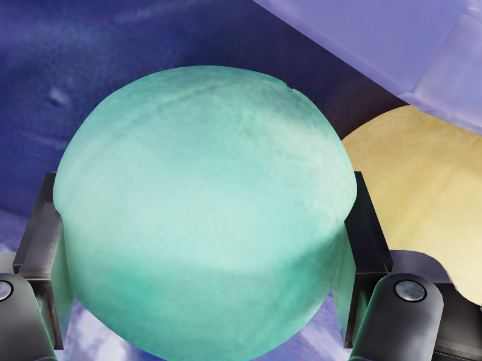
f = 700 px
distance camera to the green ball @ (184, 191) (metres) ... 0.13
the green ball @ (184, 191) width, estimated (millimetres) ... 60
